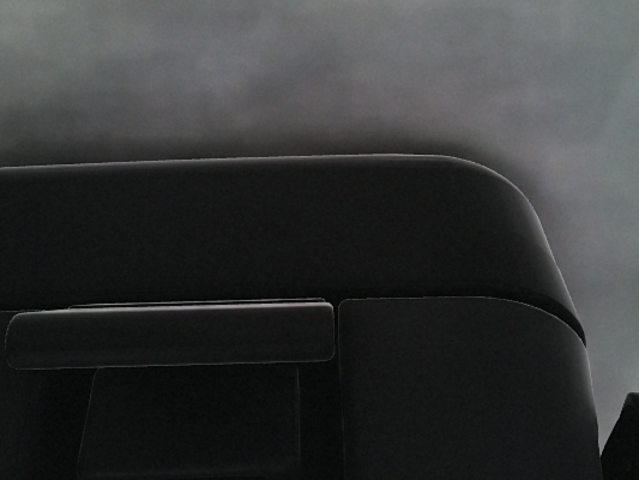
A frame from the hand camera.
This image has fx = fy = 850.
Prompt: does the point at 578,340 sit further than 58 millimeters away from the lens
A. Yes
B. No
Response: A. Yes

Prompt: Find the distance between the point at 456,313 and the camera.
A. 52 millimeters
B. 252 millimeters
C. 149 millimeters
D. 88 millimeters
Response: D. 88 millimeters

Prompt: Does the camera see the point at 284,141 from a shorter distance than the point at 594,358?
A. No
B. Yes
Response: B. Yes

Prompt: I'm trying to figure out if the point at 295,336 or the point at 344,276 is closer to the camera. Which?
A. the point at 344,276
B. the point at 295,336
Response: B. the point at 295,336

